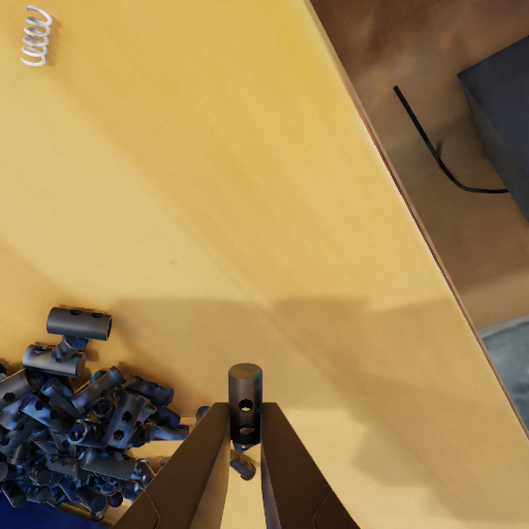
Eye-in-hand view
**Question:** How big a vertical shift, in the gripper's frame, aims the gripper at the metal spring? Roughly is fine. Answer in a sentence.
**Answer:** In the tool frame, the up-or-down offset from the tool line to the metal spring is 3 inches up.

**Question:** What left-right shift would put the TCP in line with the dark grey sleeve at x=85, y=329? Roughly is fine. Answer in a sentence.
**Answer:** The left-right offset of the dark grey sleeve at x=85, y=329 with respect to the end effector is 2 inches to the left.

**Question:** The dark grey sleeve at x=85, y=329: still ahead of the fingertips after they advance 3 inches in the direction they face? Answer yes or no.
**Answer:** No

